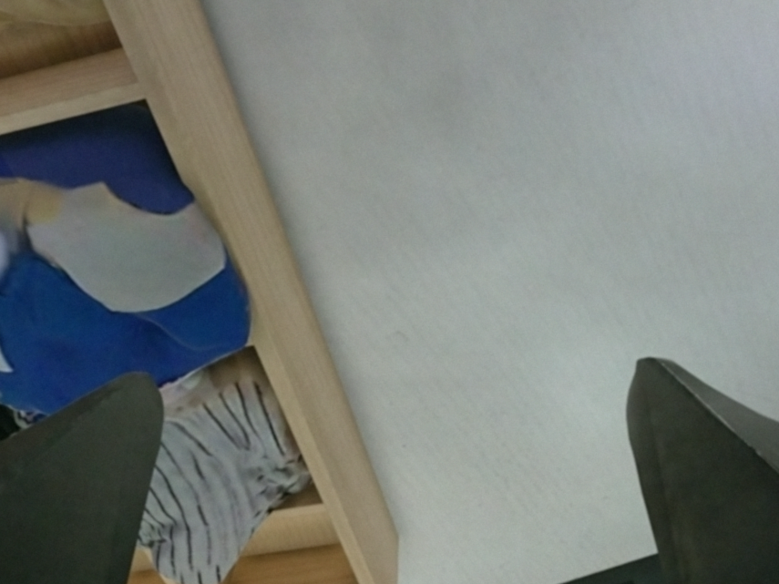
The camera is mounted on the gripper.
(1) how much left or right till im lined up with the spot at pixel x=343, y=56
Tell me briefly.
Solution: 0.6 inches to the left.
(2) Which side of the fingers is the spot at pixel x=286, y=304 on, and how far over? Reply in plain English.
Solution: Roughly 1.4 inches to the left for the spot at pixel x=286, y=304.
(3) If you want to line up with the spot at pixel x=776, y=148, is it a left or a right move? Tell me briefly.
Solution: Right!
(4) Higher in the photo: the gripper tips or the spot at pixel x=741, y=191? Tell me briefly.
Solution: In the photo, the spot at pixel x=741, y=191 appears higher than the gripper tips.
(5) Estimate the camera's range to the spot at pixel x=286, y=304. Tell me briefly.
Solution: About 9.8 inches.
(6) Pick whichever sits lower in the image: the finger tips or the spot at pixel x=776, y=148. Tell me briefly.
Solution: In the image, the finger tips appear lower than the spot at pixel x=776, y=148.
